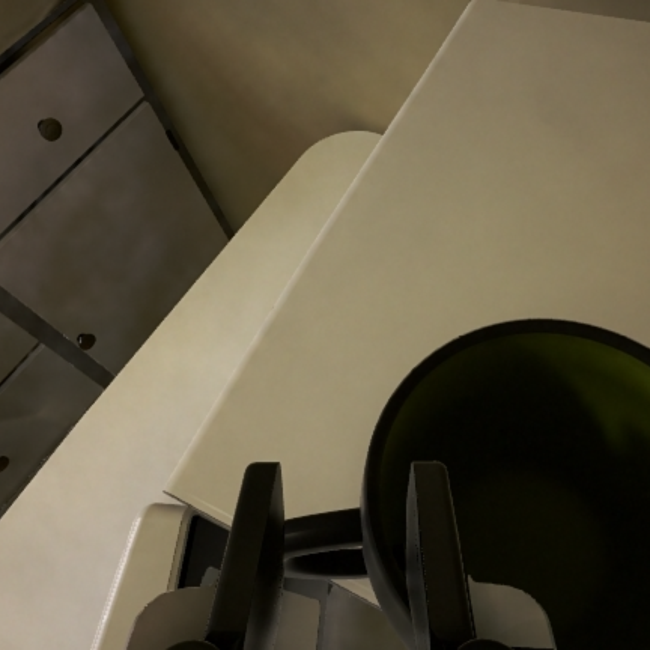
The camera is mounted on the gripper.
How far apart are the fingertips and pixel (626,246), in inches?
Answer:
8.8 inches
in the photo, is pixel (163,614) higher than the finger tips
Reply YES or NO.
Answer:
NO
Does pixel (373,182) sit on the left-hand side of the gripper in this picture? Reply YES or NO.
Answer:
NO
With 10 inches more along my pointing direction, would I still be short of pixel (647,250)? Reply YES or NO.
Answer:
NO
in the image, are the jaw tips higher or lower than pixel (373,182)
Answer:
lower
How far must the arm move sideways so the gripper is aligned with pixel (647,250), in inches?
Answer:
right by 5.5 inches
